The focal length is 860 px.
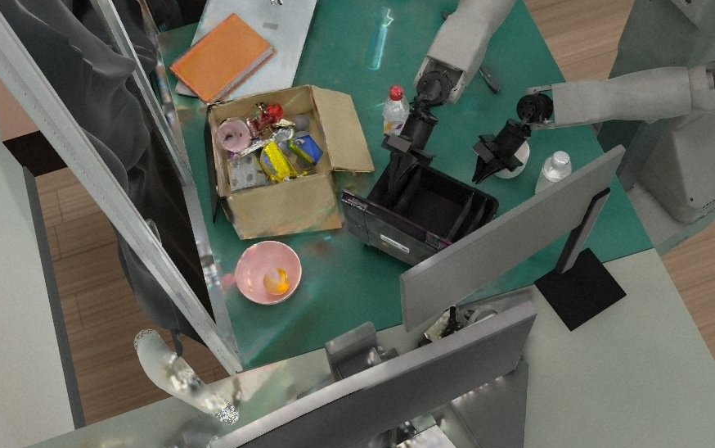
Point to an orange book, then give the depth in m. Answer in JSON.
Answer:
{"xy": [242, 49], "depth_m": 2.215}

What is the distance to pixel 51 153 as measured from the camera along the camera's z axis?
2.90m

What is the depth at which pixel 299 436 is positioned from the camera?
155.4cm

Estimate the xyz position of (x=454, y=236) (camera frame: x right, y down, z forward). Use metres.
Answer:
(0.227, 0.029, 2.016)

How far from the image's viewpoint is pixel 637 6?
6.226 ft

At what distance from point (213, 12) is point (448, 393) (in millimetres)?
1207

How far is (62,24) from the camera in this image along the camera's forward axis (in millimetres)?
1254

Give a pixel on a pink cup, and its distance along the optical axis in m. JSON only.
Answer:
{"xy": [236, 142], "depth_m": 2.082}

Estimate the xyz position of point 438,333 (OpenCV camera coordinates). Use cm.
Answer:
(18.2, 24.5, 192.7)

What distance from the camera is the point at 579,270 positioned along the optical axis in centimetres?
197.4

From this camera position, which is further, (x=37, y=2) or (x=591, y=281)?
(x=591, y=281)

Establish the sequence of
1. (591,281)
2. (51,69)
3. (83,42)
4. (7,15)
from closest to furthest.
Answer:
(7,15), (51,69), (83,42), (591,281)

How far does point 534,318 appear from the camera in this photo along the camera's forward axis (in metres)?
1.53

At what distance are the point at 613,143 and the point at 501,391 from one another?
862 mm

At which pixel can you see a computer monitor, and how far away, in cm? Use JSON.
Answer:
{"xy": [368, 386], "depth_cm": 147.0}

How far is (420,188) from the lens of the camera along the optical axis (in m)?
2.07

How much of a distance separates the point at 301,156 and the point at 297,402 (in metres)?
0.74

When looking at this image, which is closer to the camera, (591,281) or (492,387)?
(492,387)

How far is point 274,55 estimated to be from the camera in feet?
7.34

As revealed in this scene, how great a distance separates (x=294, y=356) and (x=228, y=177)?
459 mm
